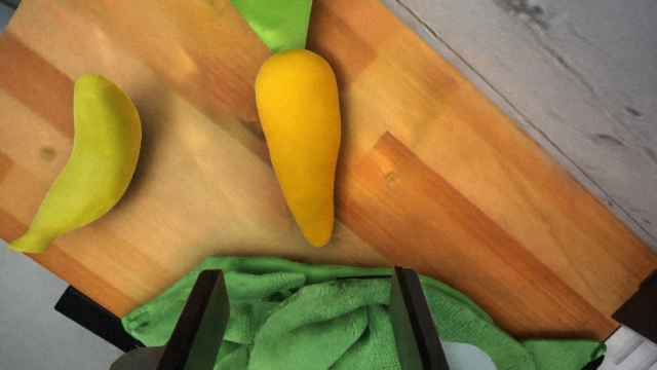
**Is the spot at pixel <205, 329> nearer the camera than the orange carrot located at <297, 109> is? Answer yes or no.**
Yes

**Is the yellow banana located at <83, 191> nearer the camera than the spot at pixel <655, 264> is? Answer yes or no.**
Yes

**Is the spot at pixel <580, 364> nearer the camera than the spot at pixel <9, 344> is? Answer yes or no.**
Yes

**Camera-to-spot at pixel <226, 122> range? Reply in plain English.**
Roughly 0.192 meters from the viewpoint.

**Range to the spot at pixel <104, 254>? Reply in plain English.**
I'd estimate 0.206 meters.

